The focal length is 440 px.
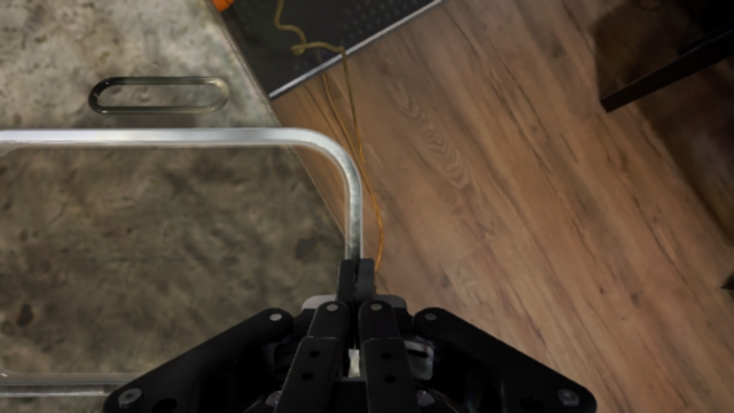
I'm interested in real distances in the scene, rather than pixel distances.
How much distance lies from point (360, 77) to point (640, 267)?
82.0 centimetres

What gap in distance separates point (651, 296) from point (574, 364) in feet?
0.820

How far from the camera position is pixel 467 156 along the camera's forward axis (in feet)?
3.537

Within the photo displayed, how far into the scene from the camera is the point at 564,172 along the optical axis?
42.47 inches

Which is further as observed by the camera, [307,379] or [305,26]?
[305,26]

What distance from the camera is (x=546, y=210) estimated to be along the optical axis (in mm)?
1075

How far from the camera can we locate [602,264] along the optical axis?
3.512 feet

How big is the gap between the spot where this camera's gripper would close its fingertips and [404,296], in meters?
0.888

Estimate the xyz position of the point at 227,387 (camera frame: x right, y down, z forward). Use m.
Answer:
(-0.042, 0.054, 0.133)

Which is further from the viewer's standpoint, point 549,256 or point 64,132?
point 549,256

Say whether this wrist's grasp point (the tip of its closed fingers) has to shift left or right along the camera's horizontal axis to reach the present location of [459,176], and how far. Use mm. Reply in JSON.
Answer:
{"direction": "right", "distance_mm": 228}

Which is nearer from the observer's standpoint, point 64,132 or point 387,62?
point 64,132

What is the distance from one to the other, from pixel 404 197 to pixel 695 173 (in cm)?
71.4

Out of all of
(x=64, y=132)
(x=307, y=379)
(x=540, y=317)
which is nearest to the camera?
(x=307, y=379)

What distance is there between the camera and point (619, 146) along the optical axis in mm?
1083

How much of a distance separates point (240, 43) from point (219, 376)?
1.088 metres

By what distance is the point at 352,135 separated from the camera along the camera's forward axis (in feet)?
3.536

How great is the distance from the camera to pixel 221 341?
0.443 ft

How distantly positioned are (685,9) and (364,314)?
4.399 ft

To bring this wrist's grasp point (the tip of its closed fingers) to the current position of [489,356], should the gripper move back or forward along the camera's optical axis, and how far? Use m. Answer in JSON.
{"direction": "back", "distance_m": 0.072}

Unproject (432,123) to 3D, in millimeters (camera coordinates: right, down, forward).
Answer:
(161, -203, 1081)

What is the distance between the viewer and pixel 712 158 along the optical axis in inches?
42.65

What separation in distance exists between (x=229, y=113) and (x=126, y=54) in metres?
0.058

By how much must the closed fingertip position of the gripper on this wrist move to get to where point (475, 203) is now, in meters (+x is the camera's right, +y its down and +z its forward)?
(0.267, -0.040, 0.874)

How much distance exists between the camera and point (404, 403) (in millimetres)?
107

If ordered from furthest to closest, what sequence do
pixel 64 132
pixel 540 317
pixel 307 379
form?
pixel 540 317 > pixel 64 132 > pixel 307 379

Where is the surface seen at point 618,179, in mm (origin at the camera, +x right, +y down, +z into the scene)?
(613, -66, 1079)
